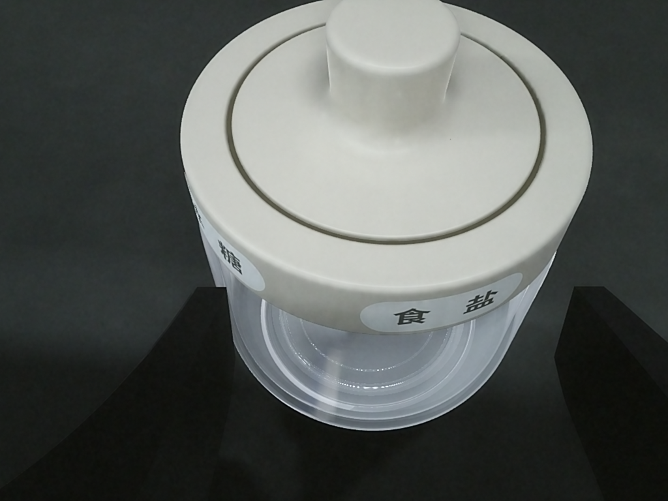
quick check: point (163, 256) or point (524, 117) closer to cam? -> Of point (163, 256) and point (524, 117), the camera is closer to point (524, 117).
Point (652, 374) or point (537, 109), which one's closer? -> Comparing point (537, 109) and point (652, 374), the smaller distance from the camera belongs to point (652, 374).
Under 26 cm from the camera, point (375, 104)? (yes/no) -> yes
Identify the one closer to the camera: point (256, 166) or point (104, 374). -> Weighing point (256, 166) against point (104, 374) for camera distance, the nearer is point (256, 166).
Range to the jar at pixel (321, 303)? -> The jar at pixel (321, 303) lies at roughly 11 cm from the camera.
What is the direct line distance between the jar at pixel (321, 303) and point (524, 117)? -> A straight line from the jar at pixel (321, 303) to point (524, 117) would be 5 cm long.
